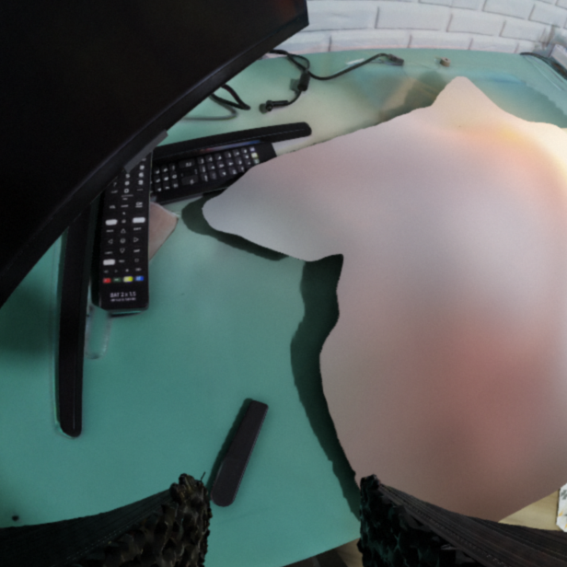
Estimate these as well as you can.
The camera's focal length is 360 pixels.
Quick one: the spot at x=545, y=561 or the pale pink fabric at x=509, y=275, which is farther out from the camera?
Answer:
the pale pink fabric at x=509, y=275
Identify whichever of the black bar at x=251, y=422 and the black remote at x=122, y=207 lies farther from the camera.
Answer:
the black remote
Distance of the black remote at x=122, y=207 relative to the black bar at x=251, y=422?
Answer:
about 0.219 metres
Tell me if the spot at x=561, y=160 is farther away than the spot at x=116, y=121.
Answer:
yes
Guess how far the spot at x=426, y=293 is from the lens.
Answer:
about 0.285 metres
